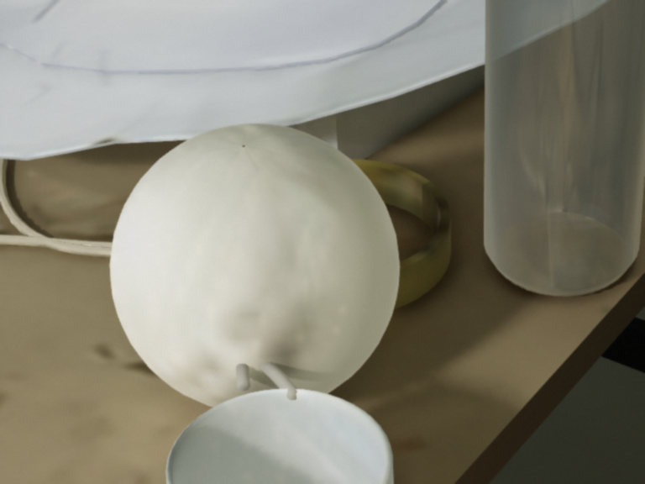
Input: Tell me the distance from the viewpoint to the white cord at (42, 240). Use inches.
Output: 26.4 inches
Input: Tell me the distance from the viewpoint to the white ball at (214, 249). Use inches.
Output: 20.5 inches
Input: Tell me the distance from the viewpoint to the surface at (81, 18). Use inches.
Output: 29.6 inches
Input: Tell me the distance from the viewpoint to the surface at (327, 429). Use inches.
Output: 20.5 inches
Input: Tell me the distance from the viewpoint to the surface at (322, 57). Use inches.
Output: 26.0 inches
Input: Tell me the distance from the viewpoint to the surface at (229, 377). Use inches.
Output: 21.0 inches
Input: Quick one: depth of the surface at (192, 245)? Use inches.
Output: 20.6 inches
